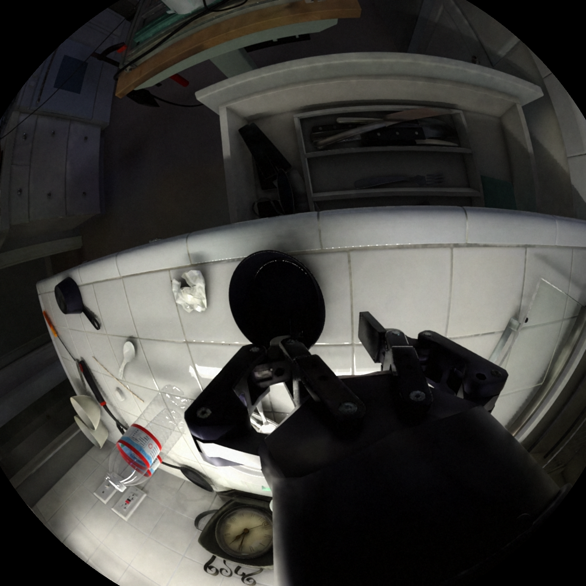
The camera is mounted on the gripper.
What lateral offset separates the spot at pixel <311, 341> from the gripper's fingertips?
0.8 centimetres to the left
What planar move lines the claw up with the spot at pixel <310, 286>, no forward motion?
0.7 centimetres to the left and 1.3 centimetres up
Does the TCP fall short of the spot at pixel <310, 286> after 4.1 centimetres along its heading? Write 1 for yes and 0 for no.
1
